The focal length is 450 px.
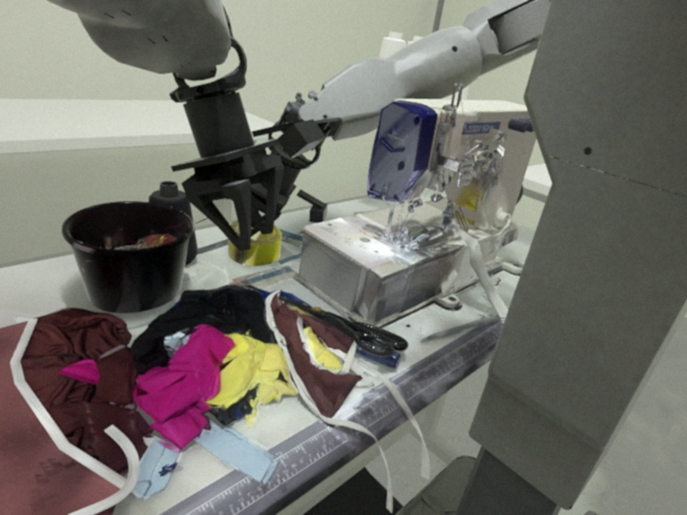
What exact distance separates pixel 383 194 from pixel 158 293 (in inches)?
13.68

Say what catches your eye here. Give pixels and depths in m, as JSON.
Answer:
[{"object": "black scissors", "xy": [378, 338], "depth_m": 0.605}, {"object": "pink fabric scraps", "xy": [182, 388], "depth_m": 0.474}, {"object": "black fabric scraps", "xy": [187, 315], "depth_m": 0.570}, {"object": "black bucket", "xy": [114, 286], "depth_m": 0.605}, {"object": "sewing machine", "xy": [445, 142], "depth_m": 0.611}]

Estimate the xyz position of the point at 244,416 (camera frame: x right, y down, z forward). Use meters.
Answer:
(-0.108, 0.174, 0.499)

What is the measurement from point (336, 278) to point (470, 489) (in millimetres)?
395

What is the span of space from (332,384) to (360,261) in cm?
17.8

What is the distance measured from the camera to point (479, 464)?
2.195 ft

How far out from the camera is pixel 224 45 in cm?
35.3

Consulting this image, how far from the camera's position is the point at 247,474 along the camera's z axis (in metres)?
0.437

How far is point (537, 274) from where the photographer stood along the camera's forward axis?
0.498m

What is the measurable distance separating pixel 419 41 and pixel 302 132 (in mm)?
424

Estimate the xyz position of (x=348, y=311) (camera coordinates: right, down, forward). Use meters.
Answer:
(0.008, 0.083, 0.686)

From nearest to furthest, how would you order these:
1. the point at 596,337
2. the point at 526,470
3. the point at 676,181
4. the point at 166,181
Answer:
the point at 676,181 → the point at 596,337 → the point at 526,470 → the point at 166,181

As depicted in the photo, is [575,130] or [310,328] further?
[310,328]

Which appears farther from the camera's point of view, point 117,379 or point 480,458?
point 480,458

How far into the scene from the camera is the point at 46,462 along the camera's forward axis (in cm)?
40.1

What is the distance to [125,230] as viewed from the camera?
704 mm

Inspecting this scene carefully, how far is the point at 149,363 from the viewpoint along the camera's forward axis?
51.6 cm

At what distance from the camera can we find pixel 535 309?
0.510 m
